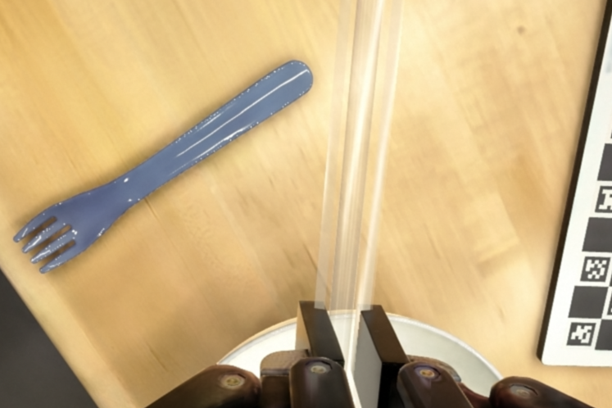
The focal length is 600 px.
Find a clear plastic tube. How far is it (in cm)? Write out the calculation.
Position in the image: (354, 190)
Endpoints: (327, 155), (387, 162)
Size in pixels = √((387 - 327)² + (162 - 155)²) = 60 px
Physical size ≈ 1.6 cm
Distance = focal length · physical size / size in pixels = 600 · 1.6 / 60 = 16.0 cm
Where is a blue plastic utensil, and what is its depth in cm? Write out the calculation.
Position in the image: (107, 200)
Endpoints: (70, 226), (308, 67)
Size in pixels = √((308 - 70)² + (226 - 67)²) = 286 px
Physical size ≈ 14.8 cm
Distance = focal length · physical size / size in pixels = 600 · 14.8 / 286 = 31.0 cm
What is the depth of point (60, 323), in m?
0.34
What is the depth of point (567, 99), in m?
0.32
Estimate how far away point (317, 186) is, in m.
0.32
